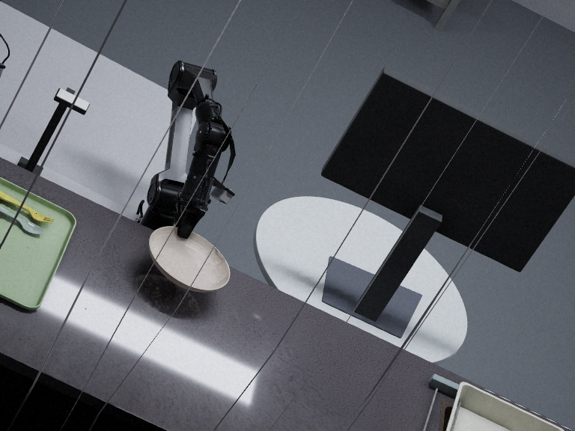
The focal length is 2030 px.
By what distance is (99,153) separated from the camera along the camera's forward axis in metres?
4.89

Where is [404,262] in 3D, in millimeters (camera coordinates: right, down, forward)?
(279, 112, 4842)

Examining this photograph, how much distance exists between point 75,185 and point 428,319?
0.97 meters

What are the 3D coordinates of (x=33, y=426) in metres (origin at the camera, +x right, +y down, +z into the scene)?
(-0.519, 0.432, 4.144)

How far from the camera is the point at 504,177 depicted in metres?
4.71

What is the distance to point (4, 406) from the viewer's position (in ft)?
13.53

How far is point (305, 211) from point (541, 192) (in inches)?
28.31

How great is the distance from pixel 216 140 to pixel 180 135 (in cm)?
22.9

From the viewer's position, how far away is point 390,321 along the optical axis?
196.17 inches

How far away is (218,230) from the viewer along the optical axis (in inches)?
242.31

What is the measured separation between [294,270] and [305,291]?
0.07 m

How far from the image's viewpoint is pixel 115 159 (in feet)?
16.08

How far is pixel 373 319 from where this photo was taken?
16.232 feet

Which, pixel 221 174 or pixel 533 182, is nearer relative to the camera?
pixel 533 182

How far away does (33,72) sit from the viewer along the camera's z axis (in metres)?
5.00

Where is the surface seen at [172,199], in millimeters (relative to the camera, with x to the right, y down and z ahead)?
(-261, -37, 4615)

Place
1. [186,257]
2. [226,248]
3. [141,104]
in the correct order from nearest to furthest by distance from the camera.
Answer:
[186,257], [141,104], [226,248]

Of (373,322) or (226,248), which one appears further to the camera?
(226,248)

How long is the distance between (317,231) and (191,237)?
70.5 centimetres

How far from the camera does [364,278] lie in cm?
507.2

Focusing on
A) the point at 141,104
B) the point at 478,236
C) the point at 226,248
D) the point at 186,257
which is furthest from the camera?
the point at 226,248

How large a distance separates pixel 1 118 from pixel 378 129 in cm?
89.5

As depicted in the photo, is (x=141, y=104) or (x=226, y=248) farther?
(x=226, y=248)
